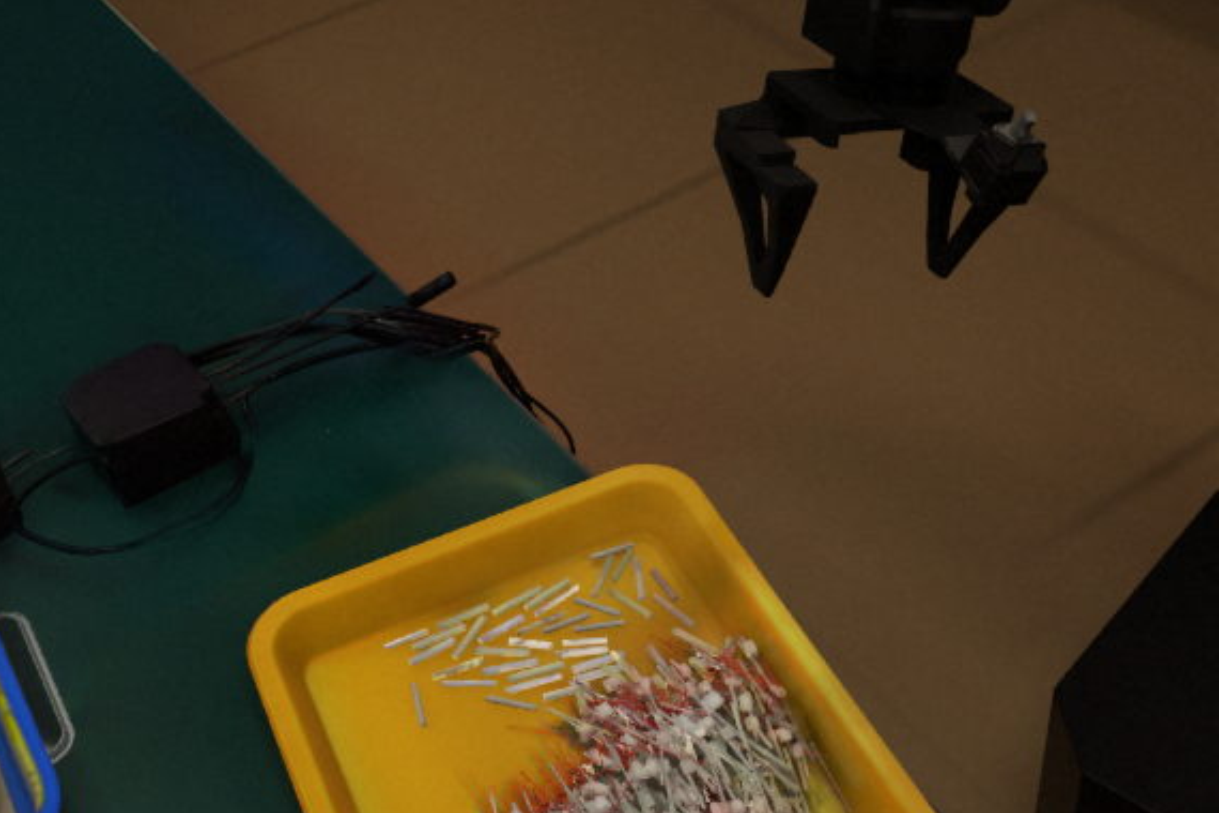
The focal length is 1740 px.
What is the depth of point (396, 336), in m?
1.108
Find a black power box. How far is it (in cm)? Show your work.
Pixel: (125, 422)
Endpoints: (119, 356), (183, 483)
Apparent span = √((183 − 119)² + (483 − 356)²) = 142 px
Real span ≈ 9.1 cm
Distance = focal length × real span / apparent span = 1740 × 9.1 / 142 = 111.5 cm
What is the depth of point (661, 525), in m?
0.975
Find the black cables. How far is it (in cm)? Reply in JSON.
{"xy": [441, 349], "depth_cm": 111.1}
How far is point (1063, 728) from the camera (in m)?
1.456
